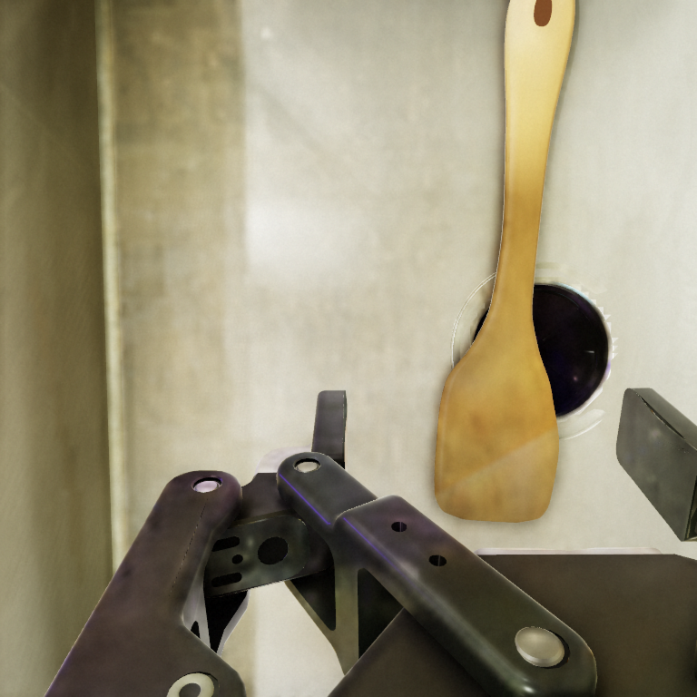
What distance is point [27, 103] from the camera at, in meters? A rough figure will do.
Estimated at 0.28m.
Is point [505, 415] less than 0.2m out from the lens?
No.
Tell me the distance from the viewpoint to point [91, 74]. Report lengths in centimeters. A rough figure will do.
35cm or so.
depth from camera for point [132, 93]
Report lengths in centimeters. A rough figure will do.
The depth is 37cm.
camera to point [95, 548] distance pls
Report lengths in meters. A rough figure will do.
It's roughly 0.35m from the lens.
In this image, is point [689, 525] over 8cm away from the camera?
Yes.
